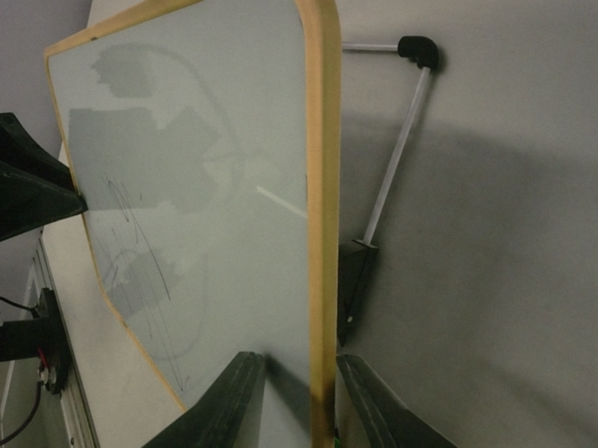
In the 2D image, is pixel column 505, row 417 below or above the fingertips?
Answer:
Below.
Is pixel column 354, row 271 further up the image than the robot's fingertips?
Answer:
Yes.
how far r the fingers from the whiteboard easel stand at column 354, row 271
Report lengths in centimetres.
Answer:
Around 7.5 cm.
